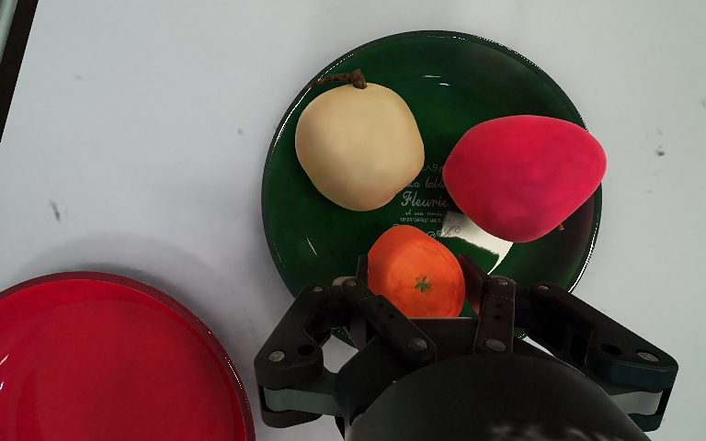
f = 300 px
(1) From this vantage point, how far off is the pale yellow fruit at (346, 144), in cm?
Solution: It's roughly 17.4 cm from the lens.
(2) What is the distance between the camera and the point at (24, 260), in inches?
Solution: 9.8 in or so.
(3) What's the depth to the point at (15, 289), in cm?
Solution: It's about 21.1 cm away.
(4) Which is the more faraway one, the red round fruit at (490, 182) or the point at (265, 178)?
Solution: The farther one is the point at (265, 178).
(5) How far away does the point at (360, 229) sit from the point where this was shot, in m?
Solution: The point at (360, 229) sits about 0.234 m away.
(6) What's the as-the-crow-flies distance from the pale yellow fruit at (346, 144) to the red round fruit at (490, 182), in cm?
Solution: They're about 8.2 cm apart.
